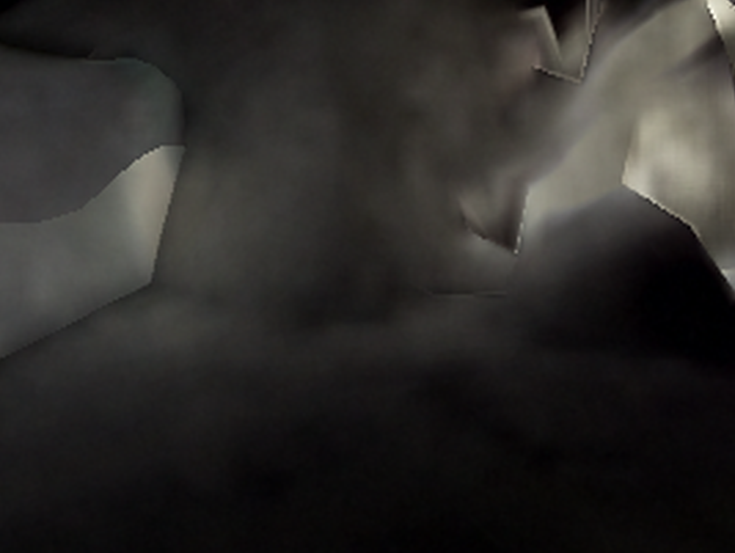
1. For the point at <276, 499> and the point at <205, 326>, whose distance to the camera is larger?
point at <205, 326>
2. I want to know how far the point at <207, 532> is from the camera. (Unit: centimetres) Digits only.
17.0
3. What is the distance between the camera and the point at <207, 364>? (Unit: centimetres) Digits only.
21.0
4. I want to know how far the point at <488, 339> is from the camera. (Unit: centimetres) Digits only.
19.3
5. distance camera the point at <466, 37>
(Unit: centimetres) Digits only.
20.5
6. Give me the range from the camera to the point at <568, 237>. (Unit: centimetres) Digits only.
18.9
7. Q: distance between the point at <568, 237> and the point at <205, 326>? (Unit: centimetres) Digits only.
8.0
